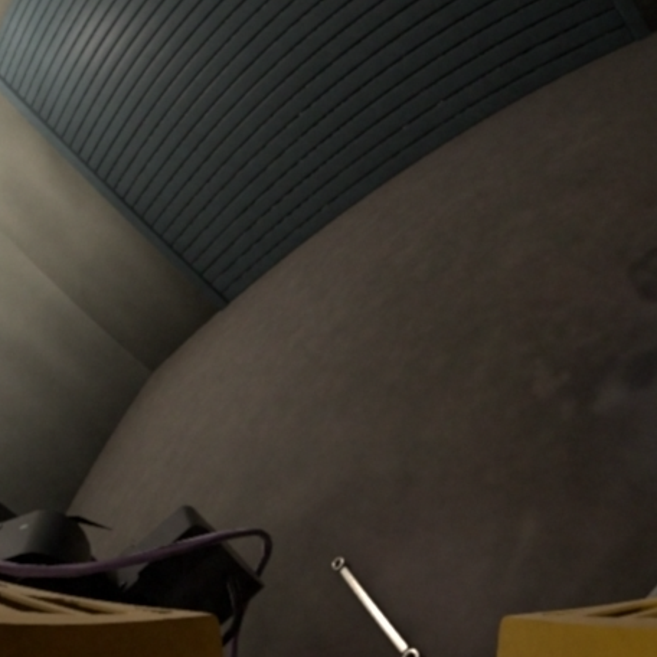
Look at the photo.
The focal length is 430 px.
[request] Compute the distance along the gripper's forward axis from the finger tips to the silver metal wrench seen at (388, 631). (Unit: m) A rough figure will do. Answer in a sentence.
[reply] Ignoring sideways offset, the silver metal wrench seen at (388, 631) is ahead of the fingertips along the gripper's axis by 0.28 meters.
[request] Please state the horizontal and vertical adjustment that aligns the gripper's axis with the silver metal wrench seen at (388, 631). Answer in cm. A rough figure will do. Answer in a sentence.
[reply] The in-plane displacement from the gripper axis to the silver metal wrench seen at (388, 631) amounts to 2 centimeters right and 15 centimeters down.
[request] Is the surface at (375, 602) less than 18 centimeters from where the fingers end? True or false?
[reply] False
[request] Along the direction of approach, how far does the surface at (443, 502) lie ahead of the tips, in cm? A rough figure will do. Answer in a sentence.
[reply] Along the tool axis, the surface at (443, 502) sits beyond the tool tip by 35 centimeters.
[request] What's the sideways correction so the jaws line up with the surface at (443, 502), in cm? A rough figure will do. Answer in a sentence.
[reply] The lateral move that lines the hand up with the surface at (443, 502) is 7 centimeters right.
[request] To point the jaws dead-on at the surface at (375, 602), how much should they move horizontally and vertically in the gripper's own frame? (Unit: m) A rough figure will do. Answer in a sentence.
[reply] The sideways and vertical offset from the gripper's axis to the surface at (375, 602) is 0.01 meters right and 0.13 meters down.
